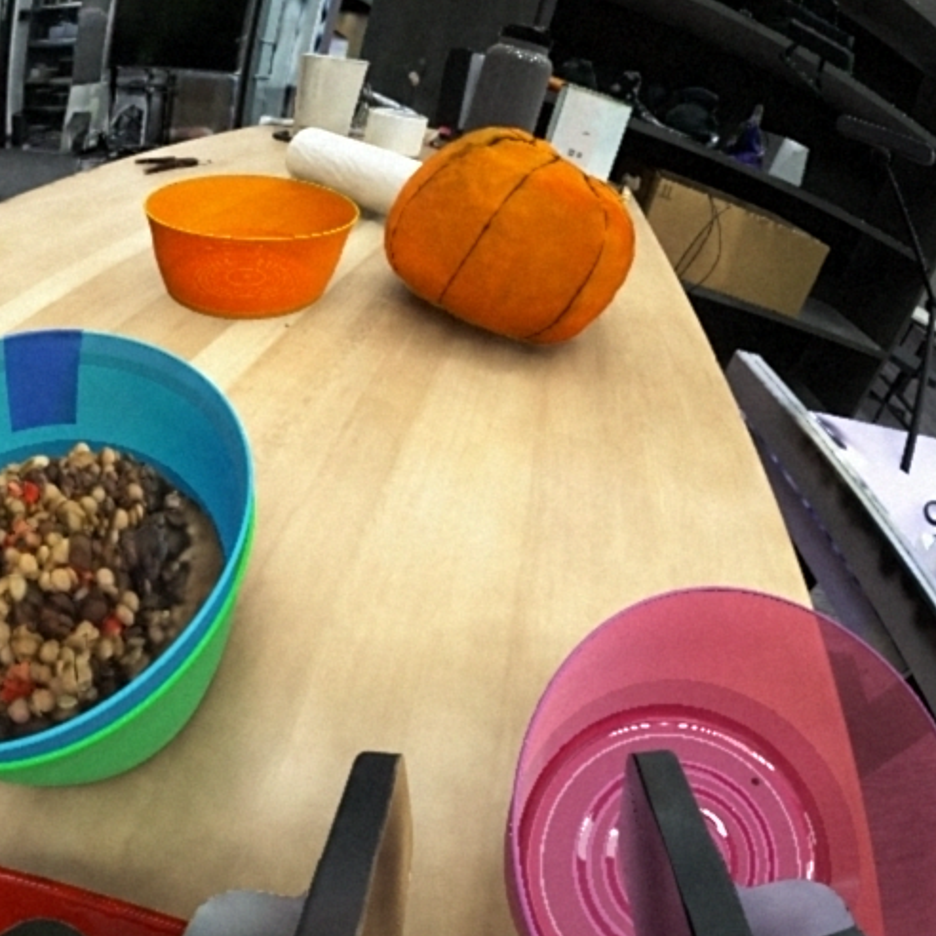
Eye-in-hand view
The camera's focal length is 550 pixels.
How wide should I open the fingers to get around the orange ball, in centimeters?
~12.9 cm
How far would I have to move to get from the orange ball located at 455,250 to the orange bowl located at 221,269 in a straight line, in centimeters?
~11.2 cm
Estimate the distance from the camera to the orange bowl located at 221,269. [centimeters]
~22.7 cm
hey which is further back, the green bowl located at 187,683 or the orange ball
the orange ball
